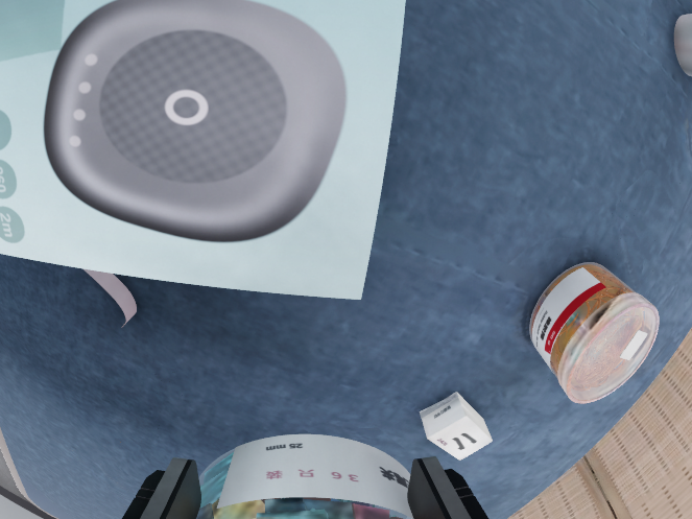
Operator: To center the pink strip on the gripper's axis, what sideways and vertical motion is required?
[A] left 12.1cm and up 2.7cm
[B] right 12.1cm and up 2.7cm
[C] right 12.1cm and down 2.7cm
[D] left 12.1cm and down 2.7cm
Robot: [A]
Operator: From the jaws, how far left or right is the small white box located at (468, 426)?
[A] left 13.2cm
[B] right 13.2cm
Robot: [B]
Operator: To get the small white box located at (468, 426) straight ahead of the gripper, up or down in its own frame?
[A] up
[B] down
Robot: [B]
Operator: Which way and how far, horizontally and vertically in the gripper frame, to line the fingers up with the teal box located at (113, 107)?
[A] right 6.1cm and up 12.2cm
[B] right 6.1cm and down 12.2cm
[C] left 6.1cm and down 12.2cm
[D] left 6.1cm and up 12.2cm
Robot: [D]
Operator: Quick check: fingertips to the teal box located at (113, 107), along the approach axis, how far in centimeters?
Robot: 0.5cm
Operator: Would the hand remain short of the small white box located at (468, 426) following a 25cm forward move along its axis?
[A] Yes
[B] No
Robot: [B]
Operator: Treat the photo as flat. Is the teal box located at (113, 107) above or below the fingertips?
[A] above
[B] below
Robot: [A]
